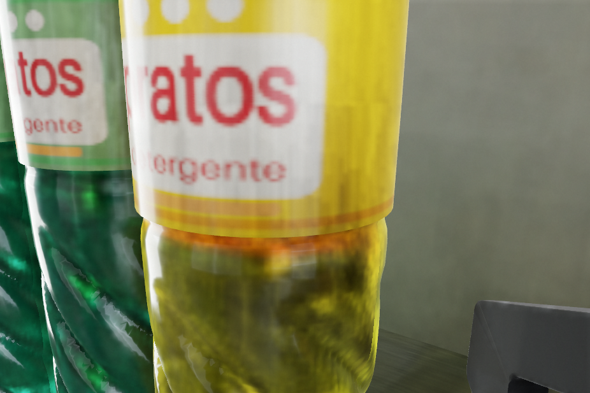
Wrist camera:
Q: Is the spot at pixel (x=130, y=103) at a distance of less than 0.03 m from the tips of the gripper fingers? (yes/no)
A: No.
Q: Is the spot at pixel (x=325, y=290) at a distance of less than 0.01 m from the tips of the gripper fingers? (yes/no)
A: No.
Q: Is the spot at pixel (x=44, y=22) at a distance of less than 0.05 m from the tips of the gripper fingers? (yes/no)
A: No.
